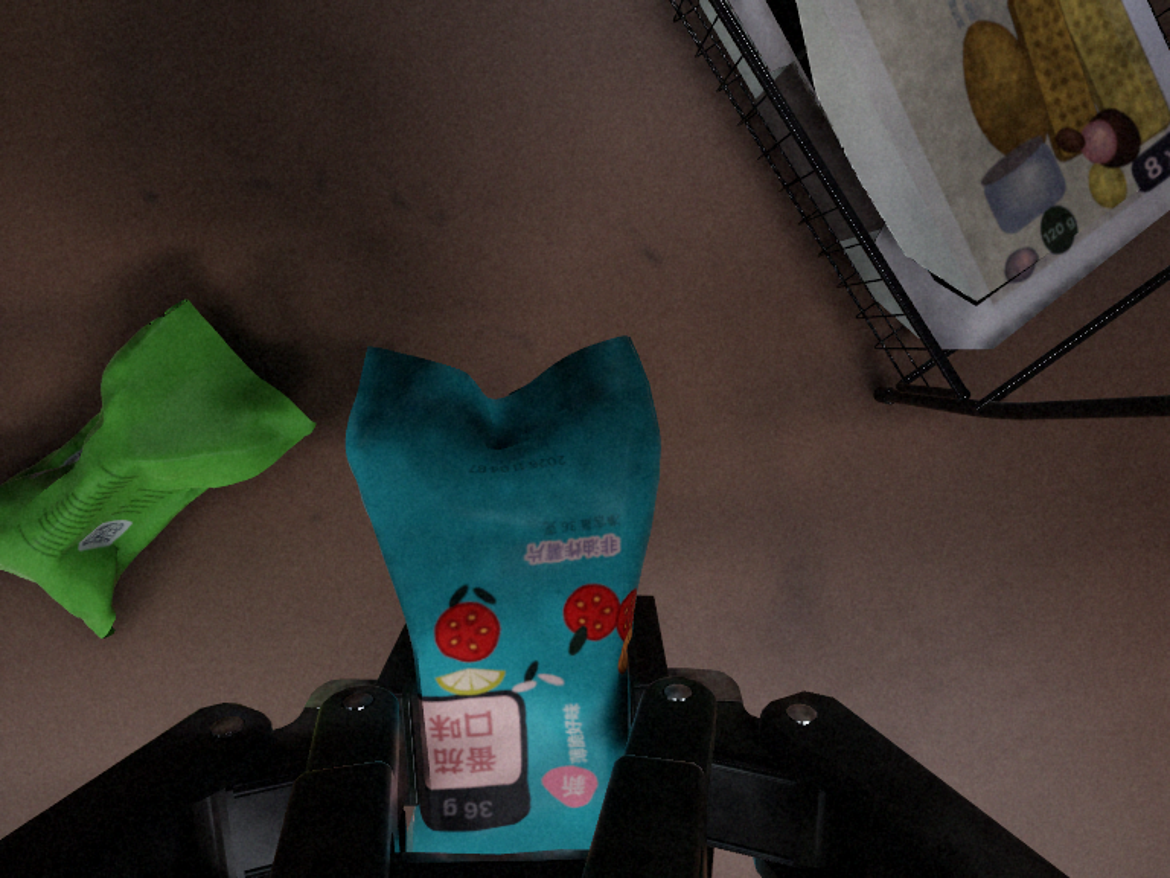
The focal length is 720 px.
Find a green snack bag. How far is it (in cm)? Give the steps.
Pixel: (151, 403)
Endpoints: (28, 580), (243, 362)
Size in pixels = sqrt((243 - 28)**2 + (580 - 362)**2) = 306 px
Physical size ~ 9.7 cm
Depth = focal length * physical size / size in pixels = 720 * 9.7 / 306 = 22.8 cm
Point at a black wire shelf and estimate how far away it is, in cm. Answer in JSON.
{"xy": [931, 395], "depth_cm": 23.2}
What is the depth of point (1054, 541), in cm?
28.6
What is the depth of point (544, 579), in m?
0.128
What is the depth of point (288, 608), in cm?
27.1
